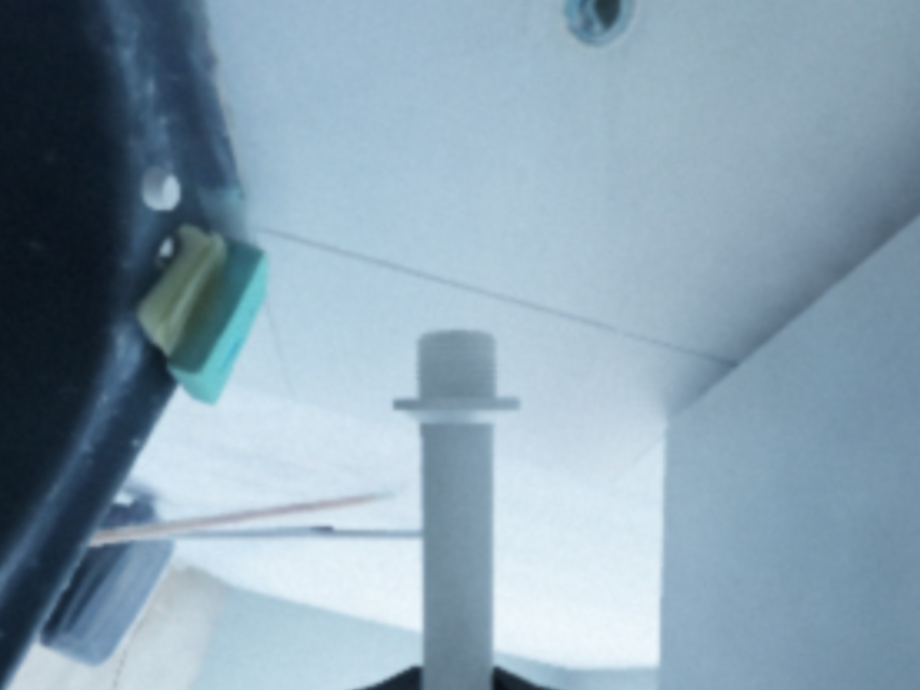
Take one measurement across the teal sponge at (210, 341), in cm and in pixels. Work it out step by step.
Actual size ≈ 12.1 cm
Edges: (186, 392), (257, 247)
Size in pixels = √((257 - 186)² + (392 - 247)²) = 161 px
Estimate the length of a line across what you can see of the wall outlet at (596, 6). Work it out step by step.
Actual size ≈ 3.9 cm
Edges: (560, 6), (639, 6)
Size in pixels = 639 - 560 = 79 px
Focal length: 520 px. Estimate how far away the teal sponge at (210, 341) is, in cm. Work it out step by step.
Distance = focal length · actual size / size in pixels = 520 · 12.1 / 161 = 39.1 cm
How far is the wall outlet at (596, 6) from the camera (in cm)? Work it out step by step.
Distance = focal length · actual size / size in pixels = 520 · 3.9 / 79 = 25.7 cm
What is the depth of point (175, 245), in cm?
36.8
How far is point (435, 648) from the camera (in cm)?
12.8
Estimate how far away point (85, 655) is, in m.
1.272
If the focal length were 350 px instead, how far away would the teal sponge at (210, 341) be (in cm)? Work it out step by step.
Distance = focal length · actual size / size in pixels = 350 · 12.1 / 161 = 26.3 cm
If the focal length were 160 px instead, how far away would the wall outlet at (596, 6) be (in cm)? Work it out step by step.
Distance = focal length · actual size / size in pixels = 160 · 3.9 / 79 = 7.9 cm
